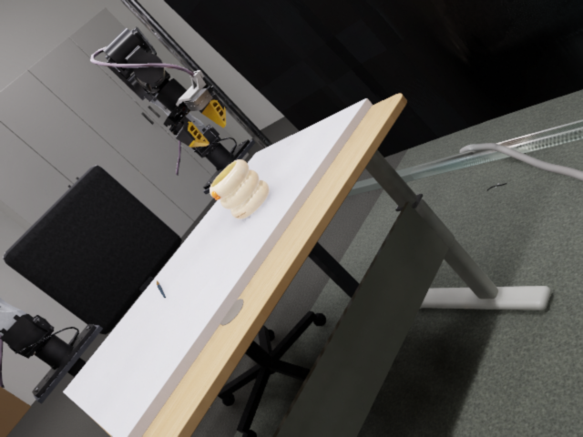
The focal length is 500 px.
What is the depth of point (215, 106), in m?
1.097
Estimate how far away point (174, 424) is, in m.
0.695
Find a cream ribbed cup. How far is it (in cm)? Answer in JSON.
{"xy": [240, 188], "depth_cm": 104.7}
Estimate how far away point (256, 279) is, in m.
0.854
